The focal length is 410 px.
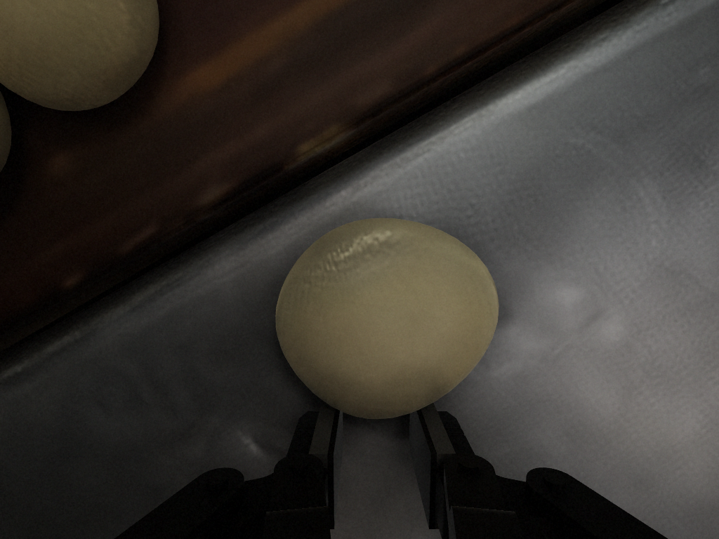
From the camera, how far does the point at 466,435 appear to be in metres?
0.151

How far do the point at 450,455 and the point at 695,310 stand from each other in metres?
0.109

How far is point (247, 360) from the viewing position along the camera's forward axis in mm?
148

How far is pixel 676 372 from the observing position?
0.149 m

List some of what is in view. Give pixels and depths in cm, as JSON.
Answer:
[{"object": "cream dough ball", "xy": [350, 329], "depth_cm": 10.4}]

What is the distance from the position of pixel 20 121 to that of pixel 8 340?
9.0 centimetres

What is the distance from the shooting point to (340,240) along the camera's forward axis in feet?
0.364

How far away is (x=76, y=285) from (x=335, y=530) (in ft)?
0.435

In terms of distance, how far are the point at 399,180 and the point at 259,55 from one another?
0.064m

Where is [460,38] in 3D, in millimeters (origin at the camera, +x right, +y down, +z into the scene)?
(34, -79, 140)

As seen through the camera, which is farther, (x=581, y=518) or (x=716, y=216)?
(x=716, y=216)

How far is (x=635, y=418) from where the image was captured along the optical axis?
0.151 meters

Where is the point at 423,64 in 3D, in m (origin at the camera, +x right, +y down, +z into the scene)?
(0.022, -0.071, 0.141)

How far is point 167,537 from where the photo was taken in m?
0.079

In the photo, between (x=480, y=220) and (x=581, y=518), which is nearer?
(x=581, y=518)

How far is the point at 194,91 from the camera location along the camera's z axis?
0.141 m

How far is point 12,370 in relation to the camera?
0.149 meters
